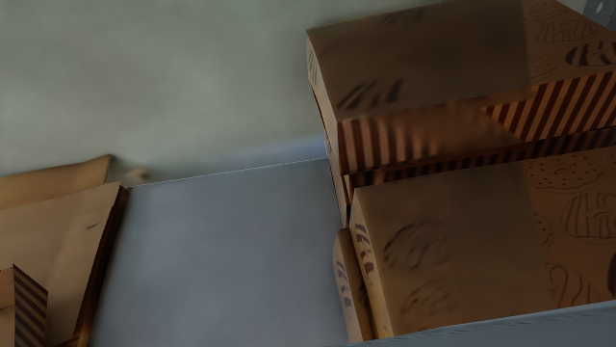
1. Judging by depth only, is the spot at pixel x=313, y=48 nearer to the viewer than the brown cardboard box at x=364, y=84?
No
2. Judging by depth only, is the spot at pixel x=361, y=246 nearer to the viewer than the spot at pixel x=55, y=173?
Yes
3. Judging by depth only, is the spot at pixel x=344, y=230 nearer to the viewer than the spot at pixel x=61, y=254?
Yes
4. Depth to the spot at pixel x=27, y=304, please.
12.7 inches
